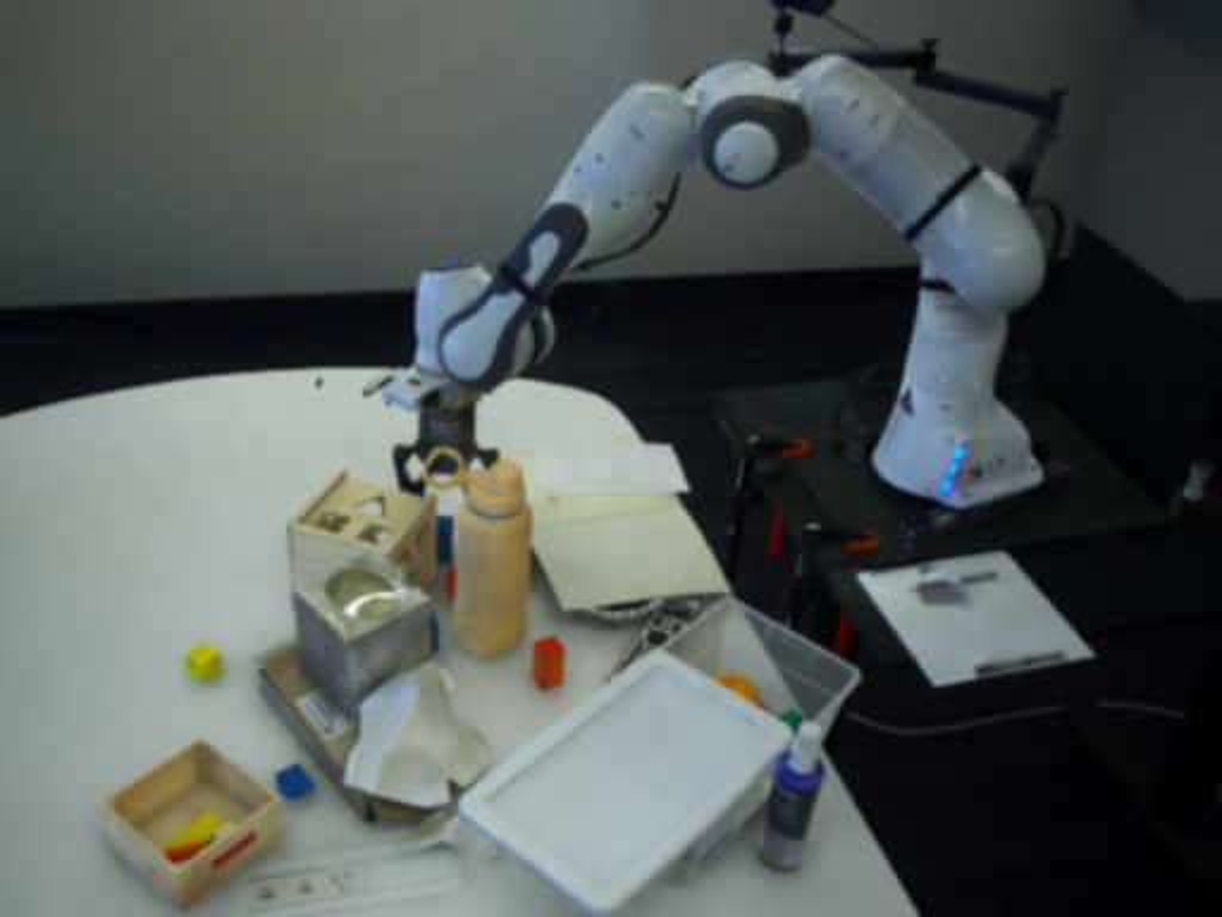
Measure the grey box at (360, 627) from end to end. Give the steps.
Actual size ≈ 14.2 cm
Edges: (318, 575), (396, 673)
Size in the image = √((396 − 318)² + (673 − 575)²) = 125 px
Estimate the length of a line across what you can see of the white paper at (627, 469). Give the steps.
Actual size ≈ 21.5 cm
Edges: (537, 469), (682, 469)
Size in the image = 682 − 537 = 145 px
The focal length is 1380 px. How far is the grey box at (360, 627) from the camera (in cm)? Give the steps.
Distance from the camera = focal length × actual size ÷ size in the image = 1380 × 14.2 ÷ 125 = 156.8 cm
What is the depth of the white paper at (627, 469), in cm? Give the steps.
Distance from the camera = focal length × actual size ÷ size in the image = 1380 × 21.5 ÷ 145 = 204.6 cm
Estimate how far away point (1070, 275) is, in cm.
202.2
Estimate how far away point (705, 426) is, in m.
3.642
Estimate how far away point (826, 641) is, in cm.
193.7
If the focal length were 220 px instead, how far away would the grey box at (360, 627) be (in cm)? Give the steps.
Distance from the camera = focal length × actual size ÷ size in the image = 220 × 14.2 ÷ 125 = 25.0 cm
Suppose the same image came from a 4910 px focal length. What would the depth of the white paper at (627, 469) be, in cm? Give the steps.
Distance from the camera = focal length × actual size ÷ size in the image = 4910 × 21.5 ÷ 145 = 728.0 cm
